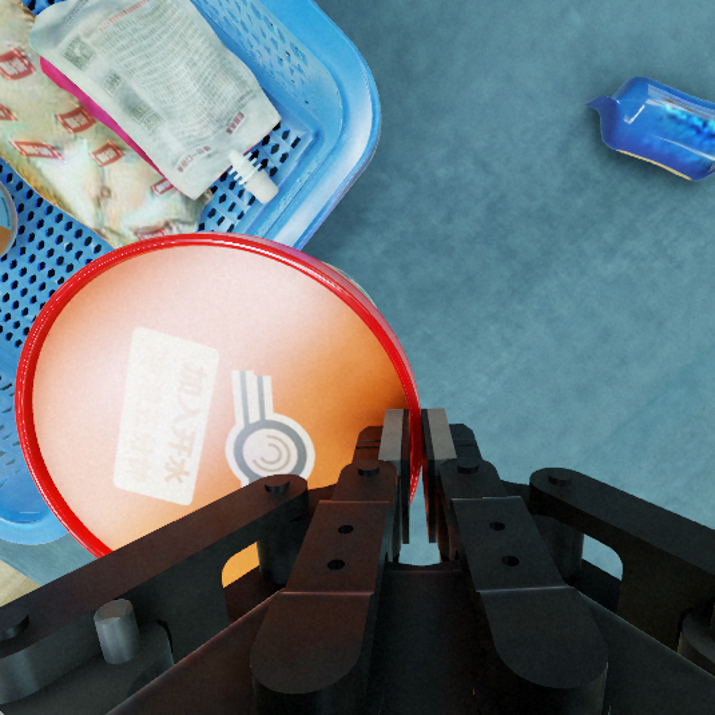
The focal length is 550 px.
Tell me the distance between the camera and the spot at pixel (465, 700). I need it in centimeters. Tell me briefly.
I'd say 5.8 cm.

Quick one: the spot at pixel (231, 223) or the spot at pixel (257, 40), which is farther out from the camera? Tell me briefly.
The spot at pixel (231, 223) is further away.

Distance from the white pouch at (95, 36) to the blue snack packet at (674, 126) in centimeters? Tell me briefly.
Approximately 32.6 cm.

Report the depth difference of the spot at pixel (253, 181) with respect to the spot at pixel (650, 640). I need it in centimeters. Tell me briefly.
The spot at pixel (253, 181) sits 29.9 cm further back.

How far away does the blue snack packet at (674, 126) sit from the point where this was shot in centimeters? Tell me briefly.
Estimated at 31.6 cm.

Need to know the nearer one: the white pouch at (95, 36) or the spot at pixel (503, 222). Tell me briefly.
The white pouch at (95, 36) is closer.

